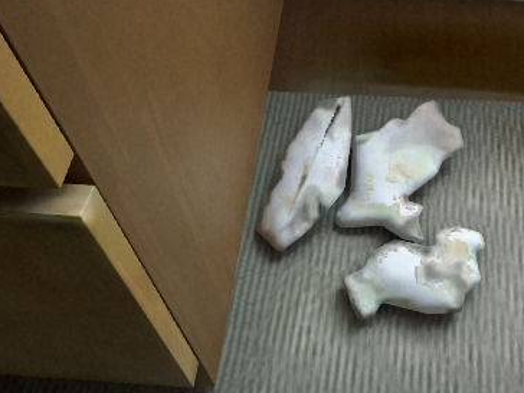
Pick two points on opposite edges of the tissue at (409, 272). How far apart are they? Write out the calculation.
Real span ≈ 10.6 cm
Edge pixels: (345, 277), (477, 268)
Span in pixels = √((477 - 345)² + (277 - 268)²) = 132 px
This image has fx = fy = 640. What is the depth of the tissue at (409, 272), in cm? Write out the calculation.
Depth = focal length · real span / span in pixels = 640 · 10.6 / 132 = 51.4 cm
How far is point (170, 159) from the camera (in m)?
0.366
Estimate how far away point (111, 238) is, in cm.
28.2
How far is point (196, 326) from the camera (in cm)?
42.5
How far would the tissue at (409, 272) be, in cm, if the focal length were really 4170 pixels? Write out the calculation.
Depth = focal length · real span / span in pixels = 4170 · 10.6 / 132 = 334.9 cm
